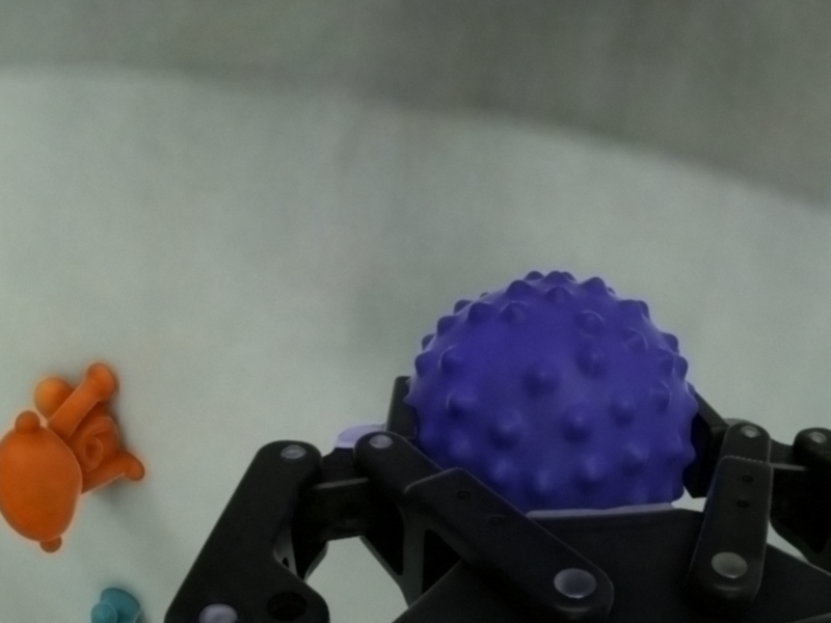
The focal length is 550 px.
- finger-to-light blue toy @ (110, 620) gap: 268 mm
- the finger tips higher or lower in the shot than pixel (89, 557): higher
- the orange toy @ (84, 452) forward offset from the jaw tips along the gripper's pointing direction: 26 mm
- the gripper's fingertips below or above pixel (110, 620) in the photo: above
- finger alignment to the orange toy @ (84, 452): left 189 mm, down 53 mm
